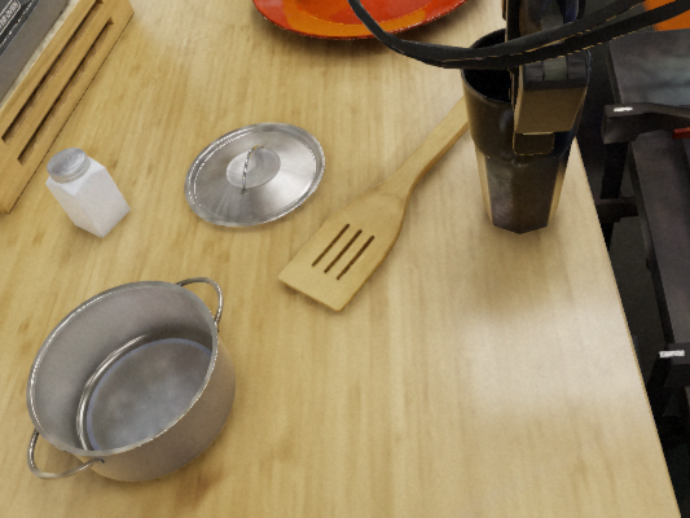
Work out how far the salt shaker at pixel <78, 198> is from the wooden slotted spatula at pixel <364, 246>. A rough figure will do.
Approx. 22 cm.
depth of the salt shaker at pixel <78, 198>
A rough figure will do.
Approx. 54 cm.
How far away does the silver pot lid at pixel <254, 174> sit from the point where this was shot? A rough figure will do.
Approx. 59 cm.
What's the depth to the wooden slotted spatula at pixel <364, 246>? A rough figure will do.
Approx. 52 cm.
